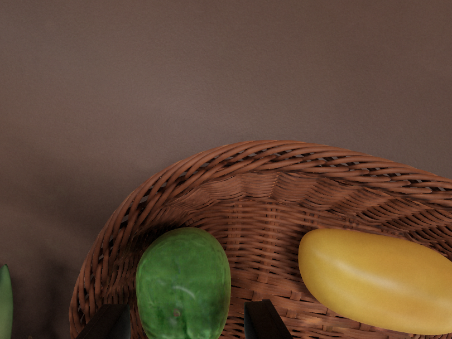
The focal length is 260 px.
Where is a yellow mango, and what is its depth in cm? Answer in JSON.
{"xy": [351, 263], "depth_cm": 16.5}
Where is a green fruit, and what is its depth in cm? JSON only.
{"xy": [184, 320], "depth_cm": 14.2}
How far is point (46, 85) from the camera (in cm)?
21.4
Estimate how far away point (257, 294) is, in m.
0.21
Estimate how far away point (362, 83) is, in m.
0.22
